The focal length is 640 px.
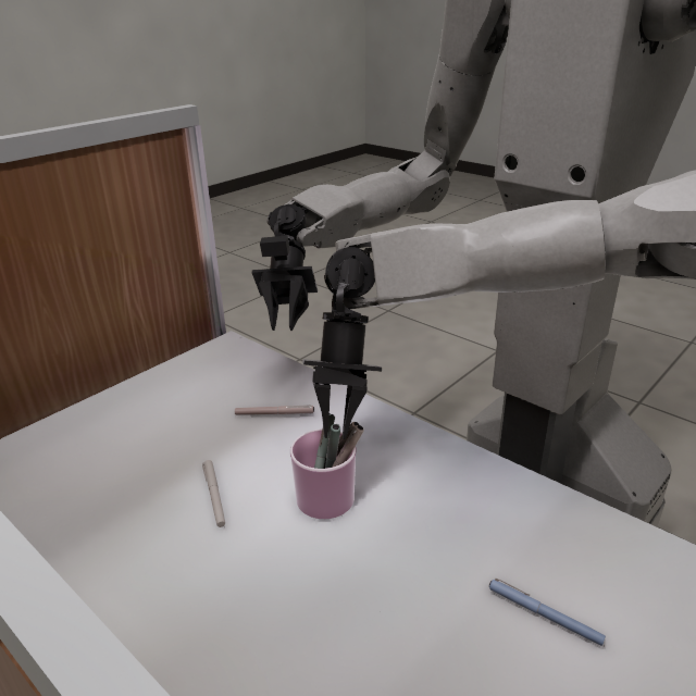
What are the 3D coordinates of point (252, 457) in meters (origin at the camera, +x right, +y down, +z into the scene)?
(-0.152, 0.175, 1.031)

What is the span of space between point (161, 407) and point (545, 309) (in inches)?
29.14

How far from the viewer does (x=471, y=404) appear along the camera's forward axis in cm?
243.4

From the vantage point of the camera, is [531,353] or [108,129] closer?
[108,129]

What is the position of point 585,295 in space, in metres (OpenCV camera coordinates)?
(0.431, -0.096, 1.170)

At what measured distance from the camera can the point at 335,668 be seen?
714mm

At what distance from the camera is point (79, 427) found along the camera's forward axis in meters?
1.107

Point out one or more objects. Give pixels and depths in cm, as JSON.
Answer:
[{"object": "blue pen", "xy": [543, 609], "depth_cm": 76.0}, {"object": "pink pen holder cup", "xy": [310, 482], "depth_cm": 87.5}]

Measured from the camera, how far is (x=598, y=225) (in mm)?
735

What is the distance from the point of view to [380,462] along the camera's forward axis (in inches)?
39.94

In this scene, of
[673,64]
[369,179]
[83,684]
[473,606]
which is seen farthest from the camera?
[369,179]

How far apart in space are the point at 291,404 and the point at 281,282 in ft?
0.749

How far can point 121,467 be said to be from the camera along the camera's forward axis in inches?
39.99

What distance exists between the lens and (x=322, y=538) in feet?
2.883

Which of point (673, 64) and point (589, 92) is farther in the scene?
point (673, 64)

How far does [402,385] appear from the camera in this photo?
255.2 centimetres

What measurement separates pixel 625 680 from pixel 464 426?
1.622 metres

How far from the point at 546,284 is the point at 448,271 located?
0.118 m
